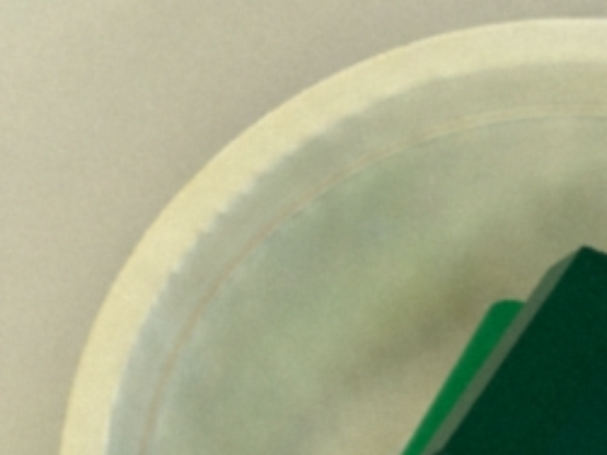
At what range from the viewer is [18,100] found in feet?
3.633

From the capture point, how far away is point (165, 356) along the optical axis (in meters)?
1.031

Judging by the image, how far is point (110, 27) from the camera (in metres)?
1.112

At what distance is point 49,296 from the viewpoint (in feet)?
3.585

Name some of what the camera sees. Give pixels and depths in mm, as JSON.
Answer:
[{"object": "dark green block", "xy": [586, 366], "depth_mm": 1010}]

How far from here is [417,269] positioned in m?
1.068

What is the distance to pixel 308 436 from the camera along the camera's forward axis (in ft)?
3.519

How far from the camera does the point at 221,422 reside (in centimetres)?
105.2
